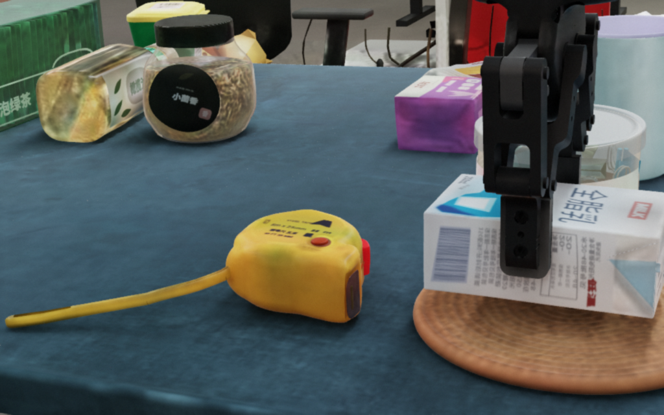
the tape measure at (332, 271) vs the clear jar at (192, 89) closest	the tape measure
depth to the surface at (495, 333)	50 centimetres
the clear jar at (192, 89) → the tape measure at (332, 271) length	37 centimetres
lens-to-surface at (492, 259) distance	49 centimetres
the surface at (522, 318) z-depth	51 centimetres
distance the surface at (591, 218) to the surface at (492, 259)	5 centimetres
